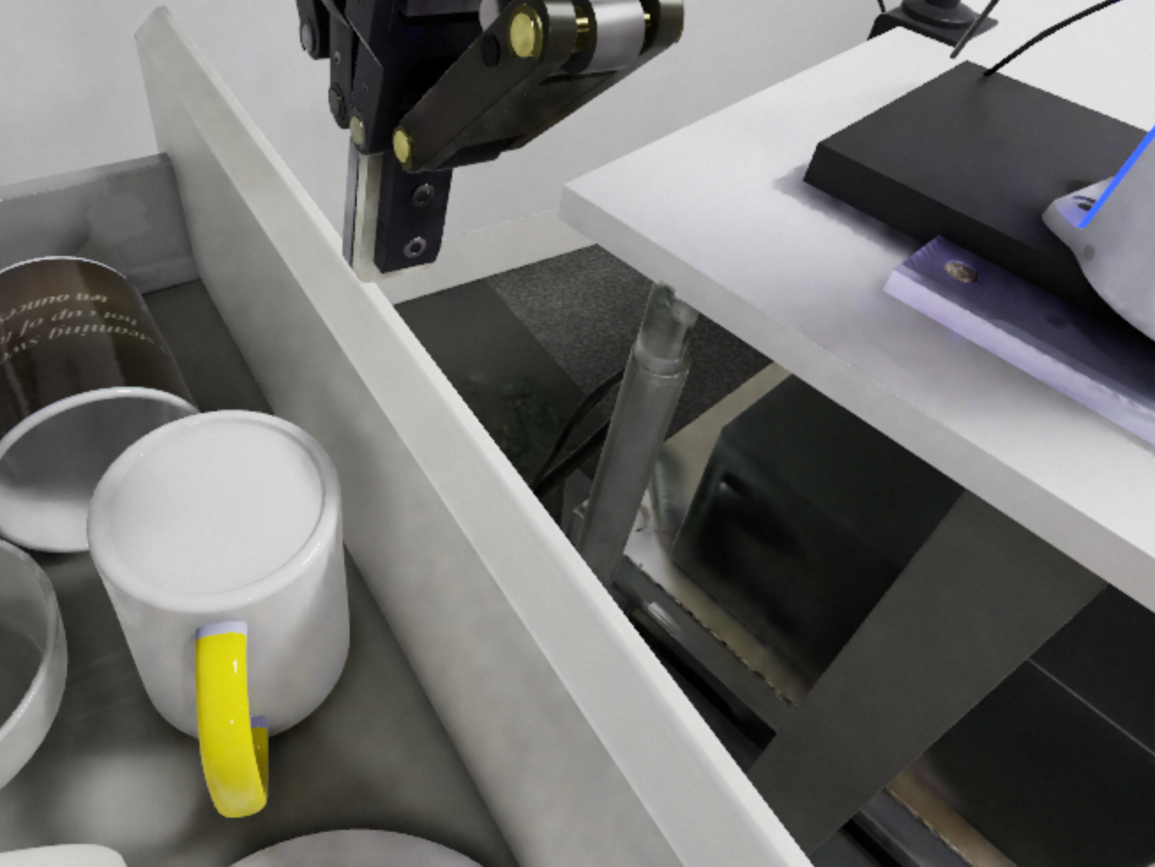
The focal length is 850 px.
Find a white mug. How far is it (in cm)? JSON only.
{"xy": [228, 615], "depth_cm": 25.2}
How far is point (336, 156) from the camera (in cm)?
129.5
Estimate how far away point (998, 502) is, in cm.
38.5
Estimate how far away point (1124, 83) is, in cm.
67.6
